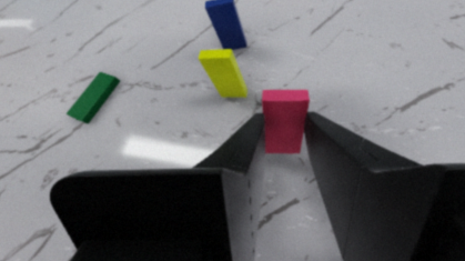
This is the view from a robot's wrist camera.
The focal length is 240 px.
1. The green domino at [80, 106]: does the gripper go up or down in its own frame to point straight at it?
down
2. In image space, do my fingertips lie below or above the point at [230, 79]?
below
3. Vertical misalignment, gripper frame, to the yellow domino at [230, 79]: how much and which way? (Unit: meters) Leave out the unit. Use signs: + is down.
-0.005
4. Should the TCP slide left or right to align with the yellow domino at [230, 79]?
left
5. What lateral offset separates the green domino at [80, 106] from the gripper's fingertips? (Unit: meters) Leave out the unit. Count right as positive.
-0.153
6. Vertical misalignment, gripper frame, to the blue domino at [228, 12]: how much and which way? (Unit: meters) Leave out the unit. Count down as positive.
-0.042
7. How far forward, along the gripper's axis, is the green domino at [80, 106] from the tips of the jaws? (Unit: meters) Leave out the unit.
0.074
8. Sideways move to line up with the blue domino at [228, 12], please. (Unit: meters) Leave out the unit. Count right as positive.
-0.032
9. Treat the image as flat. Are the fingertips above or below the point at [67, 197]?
above
